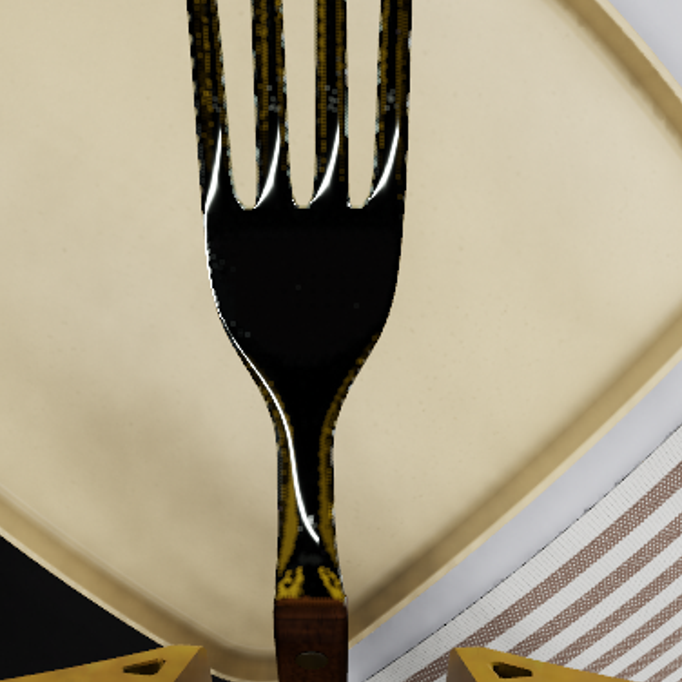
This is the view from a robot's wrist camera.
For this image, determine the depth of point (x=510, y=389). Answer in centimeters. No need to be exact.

18 cm

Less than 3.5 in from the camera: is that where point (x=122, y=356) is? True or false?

false

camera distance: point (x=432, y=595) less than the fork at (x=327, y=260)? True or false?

false

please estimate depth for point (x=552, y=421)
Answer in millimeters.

180 mm

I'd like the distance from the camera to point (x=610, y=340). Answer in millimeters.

171 mm

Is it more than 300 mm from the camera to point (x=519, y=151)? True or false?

false

